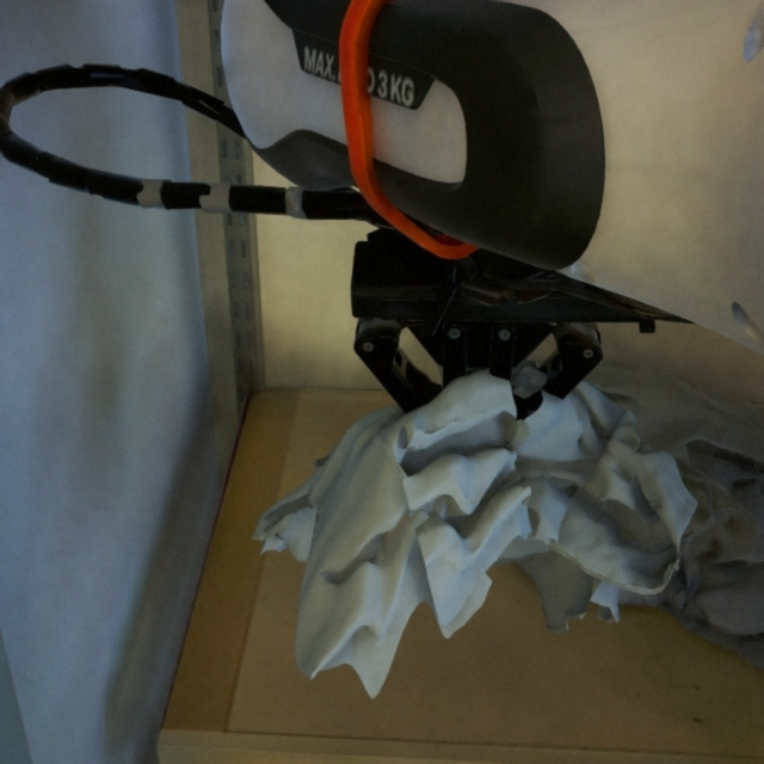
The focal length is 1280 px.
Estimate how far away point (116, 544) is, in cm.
92.0
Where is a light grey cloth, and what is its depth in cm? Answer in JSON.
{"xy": [426, 499], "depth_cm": 63.3}
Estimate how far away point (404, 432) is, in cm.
64.1
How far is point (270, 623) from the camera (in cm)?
96.2
